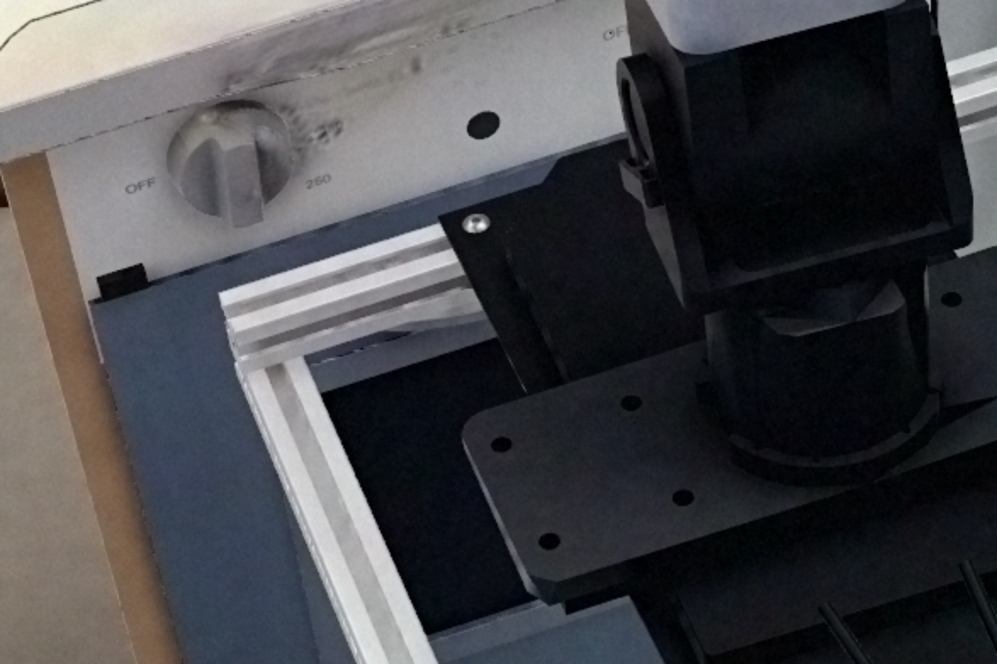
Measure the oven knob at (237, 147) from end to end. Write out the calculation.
Physical size ≈ 4.6 cm
Edges: (197, 210), (266, 103)
Size in pixels = √((266 - 197)² + (210 - 103)²) = 127 px
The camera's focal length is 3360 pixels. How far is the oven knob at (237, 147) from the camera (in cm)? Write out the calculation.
Depth = focal length × physical size / size in pixels = 3360 × 4.6 / 127 = 121.7 cm
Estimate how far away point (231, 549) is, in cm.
133.3
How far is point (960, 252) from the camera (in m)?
1.340
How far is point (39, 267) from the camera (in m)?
1.219
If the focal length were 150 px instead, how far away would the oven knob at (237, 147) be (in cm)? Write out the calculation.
Depth = focal length × physical size / size in pixels = 150 × 4.6 / 127 = 5.4 cm
